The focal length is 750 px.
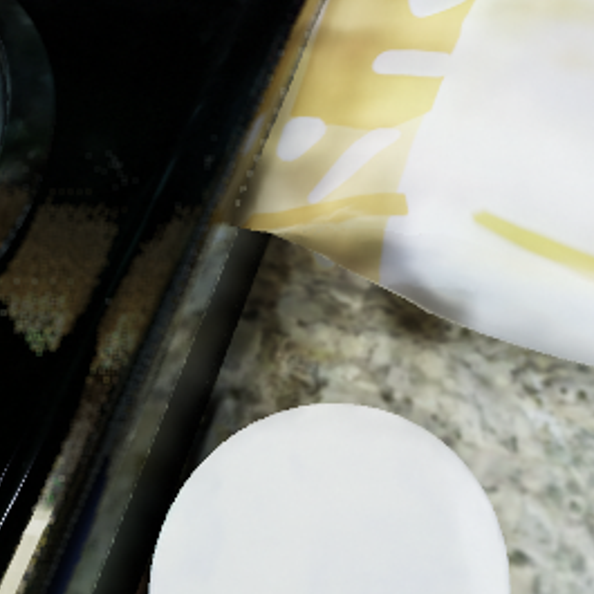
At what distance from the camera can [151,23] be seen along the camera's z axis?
0.262 meters

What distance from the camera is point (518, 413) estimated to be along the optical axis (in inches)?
9.29

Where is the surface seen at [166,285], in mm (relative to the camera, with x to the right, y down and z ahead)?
(-33, -3, 196)

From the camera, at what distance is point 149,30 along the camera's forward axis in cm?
26.0

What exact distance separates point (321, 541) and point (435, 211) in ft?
0.354

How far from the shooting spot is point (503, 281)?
21.0 cm

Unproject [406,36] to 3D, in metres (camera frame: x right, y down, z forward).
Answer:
(0.038, -0.087, 0.253)

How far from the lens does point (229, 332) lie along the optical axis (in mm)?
261

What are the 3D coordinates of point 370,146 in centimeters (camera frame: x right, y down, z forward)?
(2.3, -4.5, 22.6)

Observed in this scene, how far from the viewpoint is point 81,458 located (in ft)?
0.564

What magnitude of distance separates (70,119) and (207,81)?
0.143 feet

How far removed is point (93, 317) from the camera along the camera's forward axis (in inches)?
7.68

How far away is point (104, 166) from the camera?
22.8 centimetres

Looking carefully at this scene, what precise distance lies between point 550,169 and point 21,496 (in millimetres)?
162

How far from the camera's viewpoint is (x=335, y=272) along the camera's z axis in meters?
0.269
